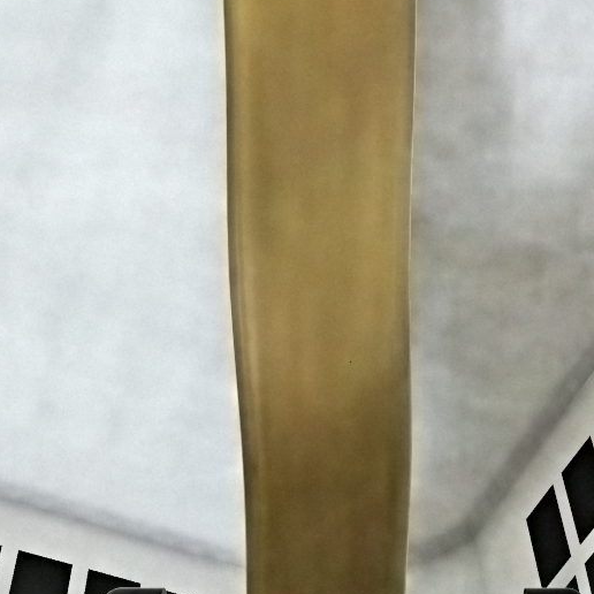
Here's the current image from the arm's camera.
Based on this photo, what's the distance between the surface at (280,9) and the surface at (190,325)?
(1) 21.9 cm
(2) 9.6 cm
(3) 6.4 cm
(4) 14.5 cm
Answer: 2
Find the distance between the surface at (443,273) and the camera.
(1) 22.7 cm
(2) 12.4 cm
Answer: 1
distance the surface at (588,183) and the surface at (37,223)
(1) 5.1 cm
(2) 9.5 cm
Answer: 2
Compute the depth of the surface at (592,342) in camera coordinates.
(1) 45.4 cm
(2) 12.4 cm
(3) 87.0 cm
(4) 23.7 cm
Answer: 4
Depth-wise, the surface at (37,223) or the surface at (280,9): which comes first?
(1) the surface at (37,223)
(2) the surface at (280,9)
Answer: 2
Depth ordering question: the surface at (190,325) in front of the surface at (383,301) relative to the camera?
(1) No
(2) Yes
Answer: 1
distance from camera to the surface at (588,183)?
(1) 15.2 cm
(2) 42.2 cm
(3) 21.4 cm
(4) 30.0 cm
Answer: 3
